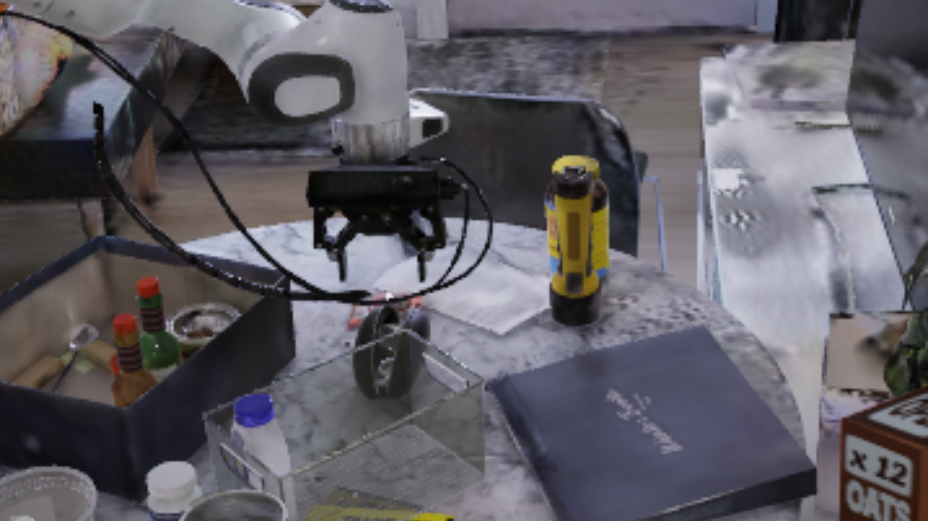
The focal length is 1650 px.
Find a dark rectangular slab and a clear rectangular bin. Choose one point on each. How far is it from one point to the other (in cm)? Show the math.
Dark rectangular slab: pixel (664, 465), depth ≈ 176.2 cm
Clear rectangular bin: pixel (353, 460), depth ≈ 163.2 cm
Offset in the image plane ≈ 31.1 cm
Depth offset = 176.2 - 163.2 = 13.0 cm
Distance = sqrt(offset in the image plane^2 + depth offset^2) = sqrt(31.1^2 + 13.0^2) = 33.7 cm
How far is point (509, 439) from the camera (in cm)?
184.9
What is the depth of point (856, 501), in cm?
163.9
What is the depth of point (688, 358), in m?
1.943
